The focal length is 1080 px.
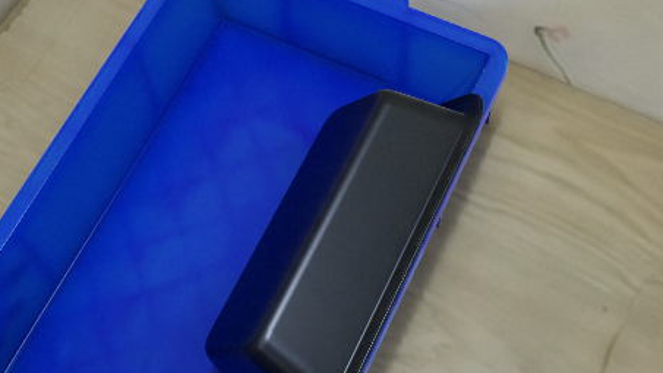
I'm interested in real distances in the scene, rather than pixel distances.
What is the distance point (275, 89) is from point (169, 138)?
8.8 centimetres

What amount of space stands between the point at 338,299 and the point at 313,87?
0.239 m

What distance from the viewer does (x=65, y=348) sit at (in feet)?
2.418

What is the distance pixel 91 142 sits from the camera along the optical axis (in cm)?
73.3

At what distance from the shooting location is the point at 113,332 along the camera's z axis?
74.0 cm

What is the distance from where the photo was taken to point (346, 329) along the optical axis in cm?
62.1

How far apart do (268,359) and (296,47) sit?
0.304 m

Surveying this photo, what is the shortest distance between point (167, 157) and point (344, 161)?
0.615 ft

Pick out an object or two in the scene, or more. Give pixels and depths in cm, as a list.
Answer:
- black cake pan [291,319]: 61.6 cm

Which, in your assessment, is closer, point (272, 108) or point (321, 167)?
point (321, 167)

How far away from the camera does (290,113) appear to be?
2.656 feet

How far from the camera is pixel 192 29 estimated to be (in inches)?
31.87

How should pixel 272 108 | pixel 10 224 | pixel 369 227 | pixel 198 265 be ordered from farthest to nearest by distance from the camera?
1. pixel 272 108
2. pixel 198 265
3. pixel 10 224
4. pixel 369 227

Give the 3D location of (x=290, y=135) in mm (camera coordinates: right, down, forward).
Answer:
(-30, -38, 801)

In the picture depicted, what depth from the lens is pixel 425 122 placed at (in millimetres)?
674

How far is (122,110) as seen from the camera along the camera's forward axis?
75.6cm

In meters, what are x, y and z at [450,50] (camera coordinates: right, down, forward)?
(0.082, -0.094, 0.740)
